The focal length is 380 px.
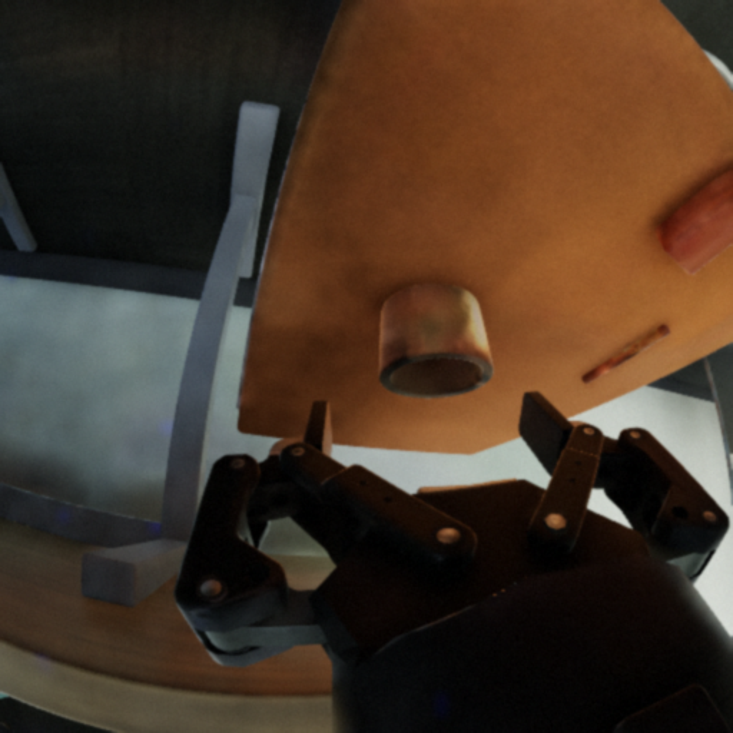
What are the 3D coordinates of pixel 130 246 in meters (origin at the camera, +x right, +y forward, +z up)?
(-0.644, 0.850, 0.327)

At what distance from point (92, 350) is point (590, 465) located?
103.8 cm

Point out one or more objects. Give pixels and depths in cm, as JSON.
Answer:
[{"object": "pen", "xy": [663, 332], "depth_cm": 21.6}]

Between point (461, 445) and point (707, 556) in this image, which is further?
point (461, 445)

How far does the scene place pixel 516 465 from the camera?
1.059m

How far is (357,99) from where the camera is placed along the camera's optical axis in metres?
0.101

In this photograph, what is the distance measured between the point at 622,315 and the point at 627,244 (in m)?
0.078

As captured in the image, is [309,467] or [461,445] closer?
[309,467]

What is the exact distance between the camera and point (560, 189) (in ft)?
0.424

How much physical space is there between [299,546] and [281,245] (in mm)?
781

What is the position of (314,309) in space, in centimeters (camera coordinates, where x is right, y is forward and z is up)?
(-3.1, 21.9, 3.4)

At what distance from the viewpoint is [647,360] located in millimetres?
274

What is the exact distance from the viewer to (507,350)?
262 mm

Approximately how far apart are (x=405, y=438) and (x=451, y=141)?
43.0cm

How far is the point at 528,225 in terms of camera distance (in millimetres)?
150

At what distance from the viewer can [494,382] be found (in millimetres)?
321

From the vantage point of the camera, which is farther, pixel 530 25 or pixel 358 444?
pixel 358 444

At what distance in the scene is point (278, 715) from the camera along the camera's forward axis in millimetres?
95
